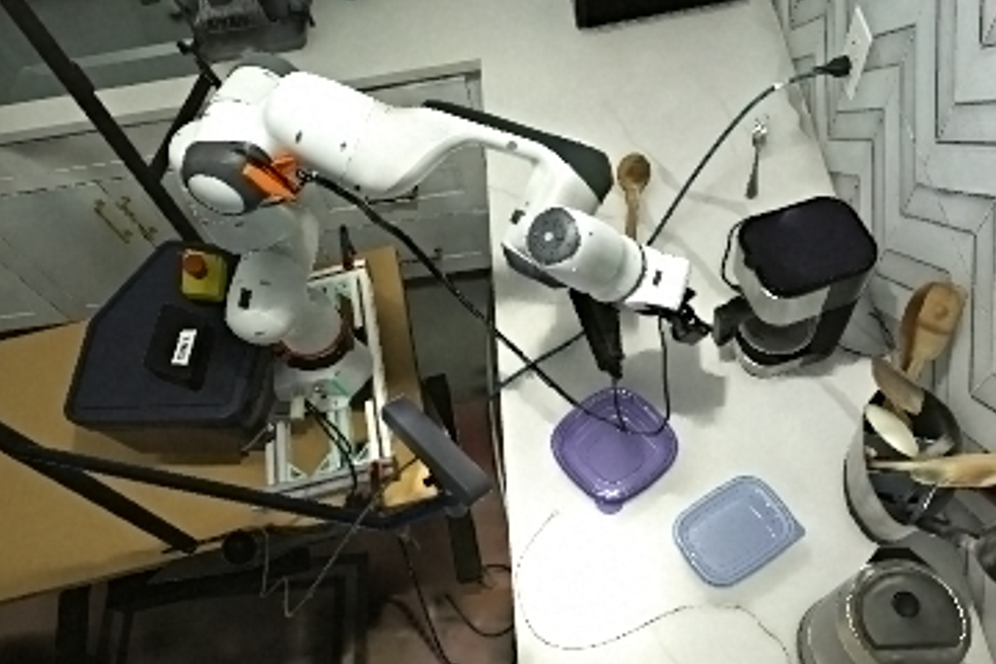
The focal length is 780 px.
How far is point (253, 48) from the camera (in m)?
1.778
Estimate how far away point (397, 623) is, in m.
2.072
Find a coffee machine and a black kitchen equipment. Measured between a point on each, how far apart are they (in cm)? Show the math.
Coffee machine: at (809, 275), depth ≈ 104.8 cm
Black kitchen equipment: at (242, 29), depth ≈ 179.5 cm
Difference across the image ≈ 122.3 cm
Depth difference = 179.5 - 104.8 = 74.7 cm
Total distance = √(difference across the image² + depth difference²) = √(122.3² + 74.7²) = 143.3 cm
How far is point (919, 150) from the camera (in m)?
1.062
